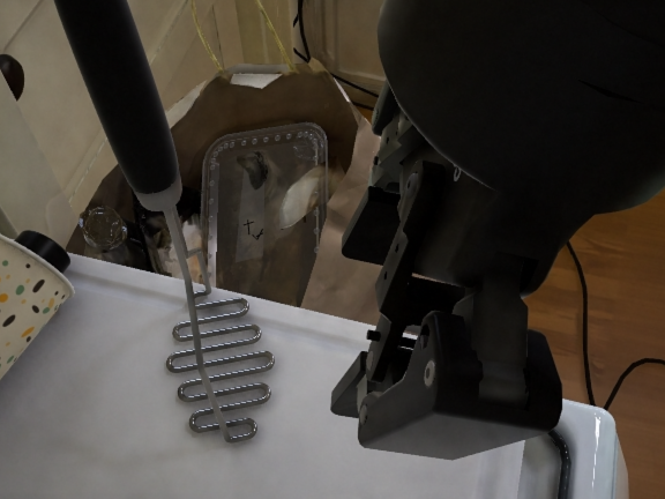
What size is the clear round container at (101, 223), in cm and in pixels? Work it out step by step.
Physical size ≈ 3.8 cm
Edges: (84, 237), (121, 218)
Size in the image = sqrt((121 - 84)^2 + (237 - 218)^2) = 42 px
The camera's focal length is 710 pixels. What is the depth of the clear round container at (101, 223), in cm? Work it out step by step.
Distance = focal length * physical size / size in the image = 710 * 3.8 / 42 = 64.2 cm
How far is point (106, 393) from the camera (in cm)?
45.2
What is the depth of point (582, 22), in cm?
10.6
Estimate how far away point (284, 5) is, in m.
1.639
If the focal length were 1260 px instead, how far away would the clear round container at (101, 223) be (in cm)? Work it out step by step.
Distance = focal length * physical size / size in the image = 1260 * 3.8 / 42 = 114.0 cm
